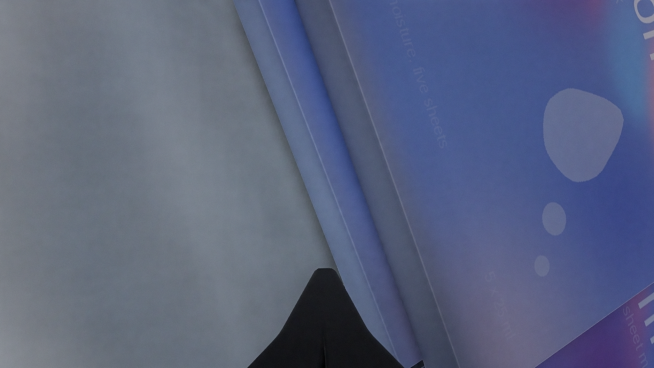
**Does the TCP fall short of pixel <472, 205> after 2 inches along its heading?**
nope

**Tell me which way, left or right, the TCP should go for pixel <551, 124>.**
right

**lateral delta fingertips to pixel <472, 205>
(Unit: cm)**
right 4.2 centimetres

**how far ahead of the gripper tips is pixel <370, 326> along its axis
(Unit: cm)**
1.9 centimetres

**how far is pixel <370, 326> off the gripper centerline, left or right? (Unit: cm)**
right 1.4 centimetres

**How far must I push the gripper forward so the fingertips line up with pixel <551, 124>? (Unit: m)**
0.052 metres

